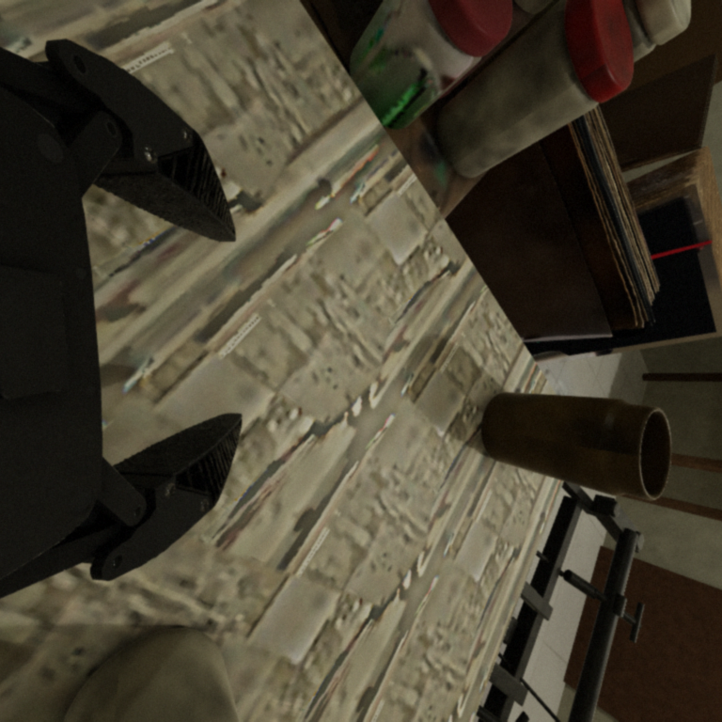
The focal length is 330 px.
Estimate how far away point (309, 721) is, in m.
0.263
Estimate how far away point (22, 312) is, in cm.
5.3
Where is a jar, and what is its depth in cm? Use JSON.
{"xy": [582, 40], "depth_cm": 27.4}
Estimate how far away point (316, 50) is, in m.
0.273
